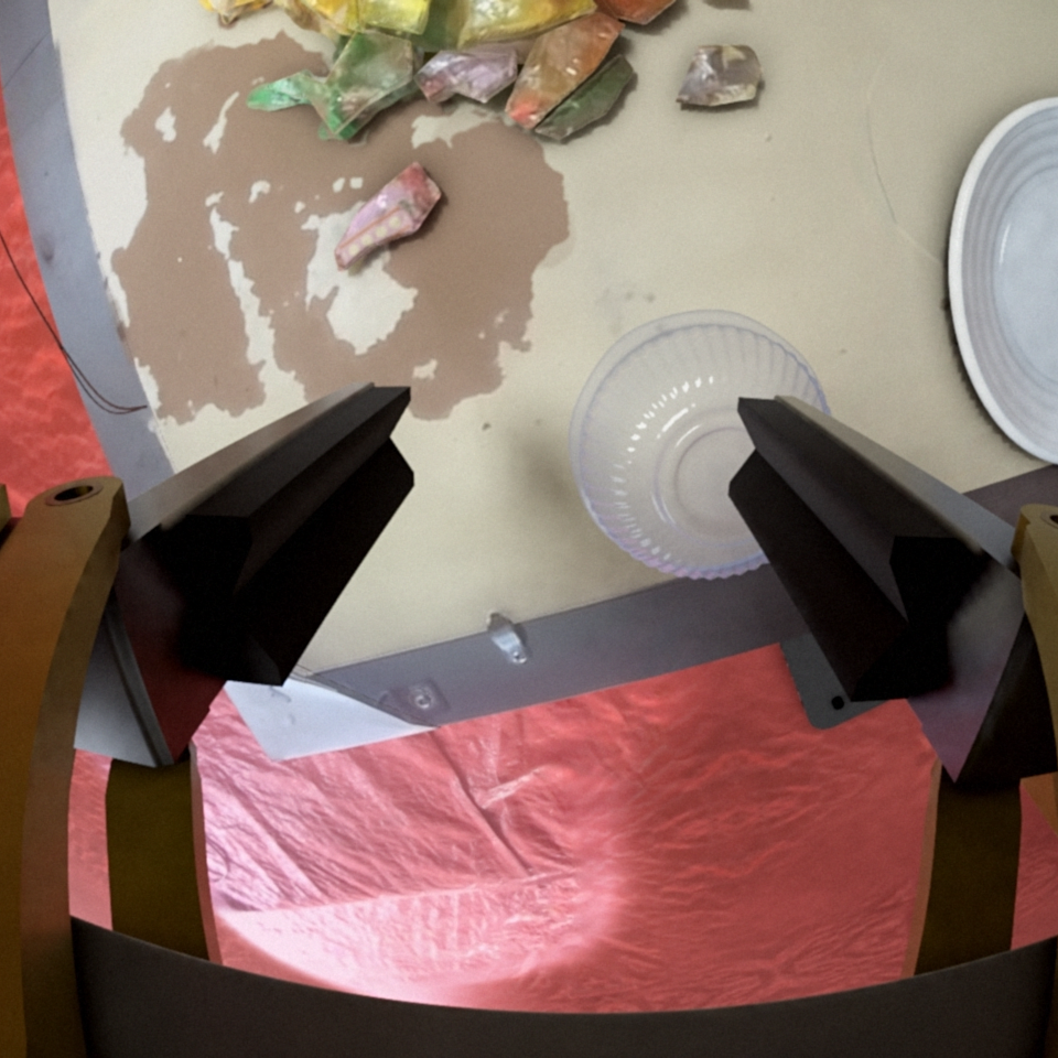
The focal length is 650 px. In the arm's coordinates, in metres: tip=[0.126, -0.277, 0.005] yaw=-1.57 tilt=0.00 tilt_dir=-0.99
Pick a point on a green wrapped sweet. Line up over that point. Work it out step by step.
Green wrapped sweet: at (376, 77)
Spot straight below the gripper: (573, 381)
Offset right in the picture: about -0.056 m
Offset up in the picture: about 0.088 m
Picture right, in the arm's axes = (cos(yaw), sin(yaw)) = (cos(-1.57), sin(-1.57)) = (0.001, -1.000)
Picture up, in the arm's axes = (-sin(yaw), cos(yaw)) = (1.000, 0.001)
Move = offset right * picture right + offset up * picture up = -0.056 * (0.001, -1.000) + 0.088 * (1.000, 0.001) = (0.088, 0.056) m
Target = tip + move = (0.126, -0.277) + (0.088, 0.056) = (0.214, -0.221) m
Distance to move = sqrt(0.088^2 + 0.056^2) = 0.104 m
Lined up to begin with (within 0.02 m)? 0.104 >= 0.02, so no
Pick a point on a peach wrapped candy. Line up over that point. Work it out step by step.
Peach wrapped candy: at (550, 52)
Spot straight below the gripper: (573, 381)
Offset right in the picture: about -0.010 m
Offset up in the picture: about 0.093 m
Picture right, in the arm's axes = (cos(yaw), sin(yaw)) = (cos(-1.57), sin(-1.57)) = (0.001, -1.000)
Picture up, in the arm's axes = (-sin(yaw), cos(yaw)) = (1.000, 0.001)
Move = offset right * picture right + offset up * picture up = -0.010 * (0.001, -1.000) + 0.093 * (1.000, 0.001) = (0.093, 0.010) m
Target = tip + move = (0.126, -0.277) + (0.093, 0.010) = (0.219, -0.267) m
Distance to move = sqrt(0.093^2 + 0.010^2) = 0.094 m
Lined up to begin with (within 0.02 m)? 0.094 >= 0.02, so no
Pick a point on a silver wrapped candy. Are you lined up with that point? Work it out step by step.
Silver wrapped candy: at (736, 62)
Spot straight below the gripper: (573, 381)
Offset right in the picture: about 0.041 m
Offset up in the picture: about 0.096 m
Picture right, in the arm's axes = (cos(yaw), sin(yaw)) = (cos(-1.57), sin(-1.57)) = (0.001, -1.000)
Picture up, in the arm's axes = (-sin(yaw), cos(yaw)) = (1.000, 0.001)
Move = offset right * picture right + offset up * picture up = 0.041 * (0.001, -1.000) + 0.096 * (1.000, 0.001) = (0.096, -0.041) m
Target = tip + move = (0.126, -0.277) + (0.096, -0.041) = (0.222, -0.318) m
Distance to move = sqrt(0.096^2 + (-0.041)^2) = 0.104 m
Lined up (within 0.02 m)? 0.104 >= 0.02, so no
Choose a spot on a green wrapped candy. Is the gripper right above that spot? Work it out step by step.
Green wrapped candy: at (590, 96)
Spot straight below the gripper: (573, 381)
Offset right in the picture: about 0.001 m
Offset up in the picture: about 0.082 m
Picture right, in the arm's axes = (cos(yaw), sin(yaw)) = (cos(-1.57), sin(-1.57)) = (0.001, -1.000)
Picture up, in the arm's axes = (-sin(yaw), cos(yaw)) = (1.000, 0.001)
Move = offset right * picture right + offset up * picture up = 0.001 * (0.001, -1.000) + 0.082 * (1.000, 0.001) = (0.082, -0.001) m
Target = tip + move = (0.126, -0.277) + (0.082, -0.001) = (0.208, -0.278) m
Distance to move = sqrt(0.082^2 + (-0.001)^2) = 0.082 m
Lined up (within 0.02 m)? 0.082 >= 0.02, so no
